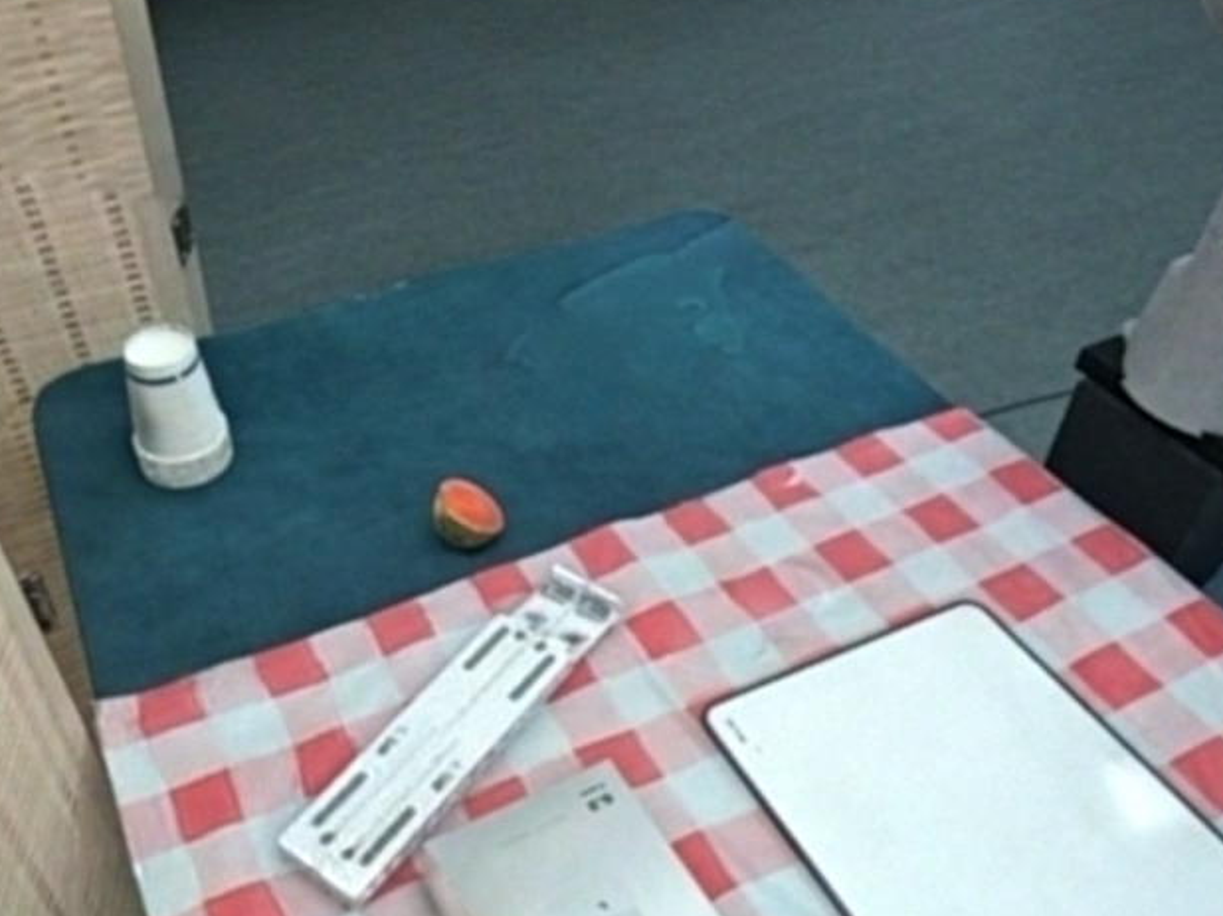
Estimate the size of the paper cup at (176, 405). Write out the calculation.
True size ≈ 10.7 cm
Edges: (166, 324), (183, 462)
Size in pixels = √((183 - 166)² + (462 - 324)²) = 139 px
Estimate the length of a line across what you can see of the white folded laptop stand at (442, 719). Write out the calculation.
True size ≈ 6.3 cm
Edges: (418, 696), (488, 762)
Size in pixels = √((488 - 418)² + (762 - 696)²) = 96 px
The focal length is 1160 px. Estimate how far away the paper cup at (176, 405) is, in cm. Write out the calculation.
Depth = focal length · true size / size in pixels = 1160 · 10.7 / 139 = 89.3 cm
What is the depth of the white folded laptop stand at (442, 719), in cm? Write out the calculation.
Depth = focal length · true size / size in pixels = 1160 · 6.3 / 96 = 76.1 cm
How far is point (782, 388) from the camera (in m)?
0.99
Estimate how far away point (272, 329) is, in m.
1.08
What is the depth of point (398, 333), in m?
1.07
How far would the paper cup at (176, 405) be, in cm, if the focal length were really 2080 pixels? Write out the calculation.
Depth = focal length · true size / size in pixels = 2080 · 10.7 / 139 = 160.1 cm
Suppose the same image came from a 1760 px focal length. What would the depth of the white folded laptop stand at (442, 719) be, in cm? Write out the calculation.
Depth = focal length · true size / size in pixels = 1760 · 6.3 / 96 = 115.5 cm
